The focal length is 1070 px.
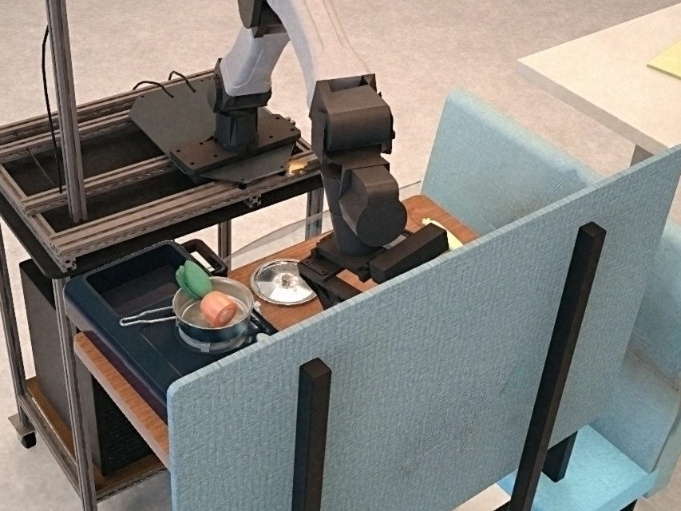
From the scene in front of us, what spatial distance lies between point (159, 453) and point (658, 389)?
725 mm

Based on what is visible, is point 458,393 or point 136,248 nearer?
point 458,393

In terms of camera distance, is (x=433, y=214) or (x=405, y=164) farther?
(x=405, y=164)

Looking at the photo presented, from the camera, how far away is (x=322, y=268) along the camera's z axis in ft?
4.001

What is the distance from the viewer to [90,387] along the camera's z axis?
170.2cm

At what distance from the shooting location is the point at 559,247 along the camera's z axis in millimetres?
1139

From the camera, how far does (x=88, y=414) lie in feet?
5.796

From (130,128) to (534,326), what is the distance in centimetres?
84.9

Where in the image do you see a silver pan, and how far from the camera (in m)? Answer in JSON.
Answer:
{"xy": [240, 293], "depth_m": 1.327}

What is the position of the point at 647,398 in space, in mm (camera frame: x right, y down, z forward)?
(440, 204, 1544)

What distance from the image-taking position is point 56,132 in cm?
166.9

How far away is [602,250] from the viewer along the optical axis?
47.52 inches

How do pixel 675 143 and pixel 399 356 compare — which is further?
pixel 675 143

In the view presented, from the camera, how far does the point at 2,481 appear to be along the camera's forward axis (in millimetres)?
2021

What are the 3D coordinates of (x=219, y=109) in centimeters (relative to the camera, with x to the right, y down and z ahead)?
(-17.6, -21.2, 156.0)

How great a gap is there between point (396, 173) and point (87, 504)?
4.659 ft

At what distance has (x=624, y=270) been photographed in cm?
127.1

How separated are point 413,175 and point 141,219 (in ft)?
4.947
